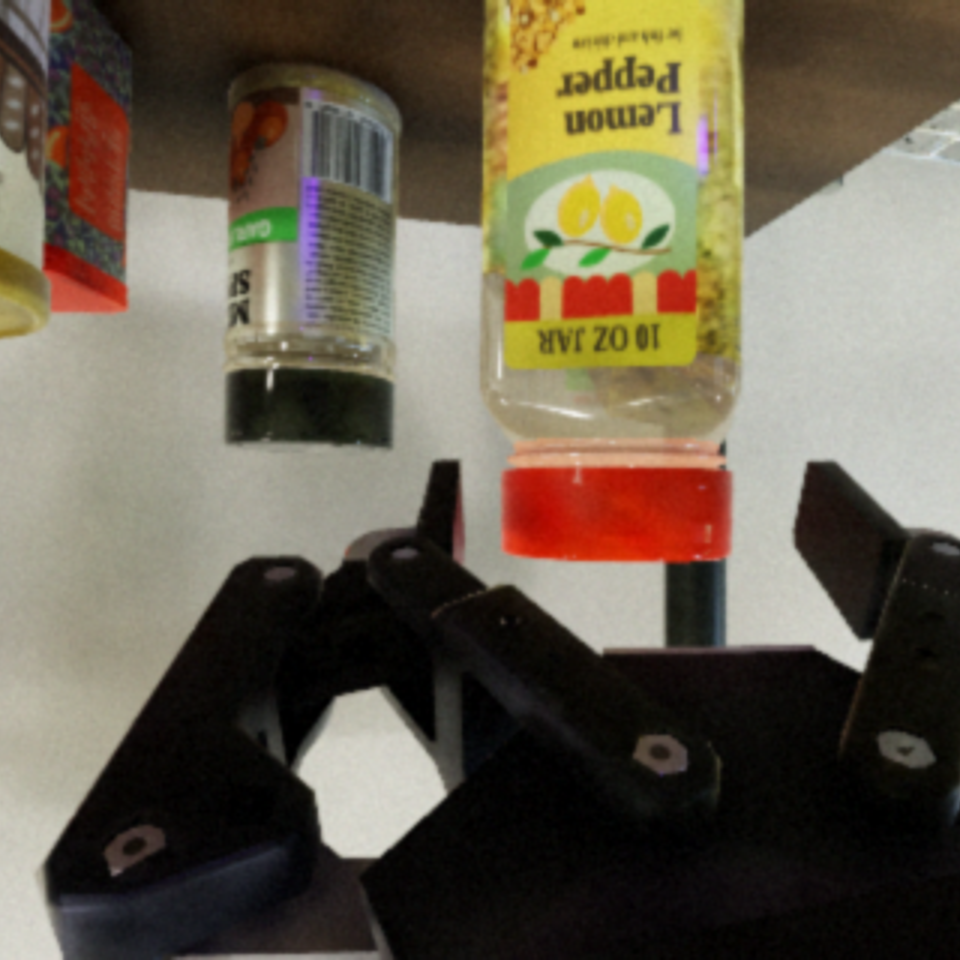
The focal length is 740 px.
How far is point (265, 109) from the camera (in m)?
0.227
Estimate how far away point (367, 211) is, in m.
0.236
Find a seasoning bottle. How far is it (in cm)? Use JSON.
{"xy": [640, 112], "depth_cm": 15.2}
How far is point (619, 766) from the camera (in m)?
0.072
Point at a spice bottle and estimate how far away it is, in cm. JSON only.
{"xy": [313, 292], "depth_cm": 22.5}
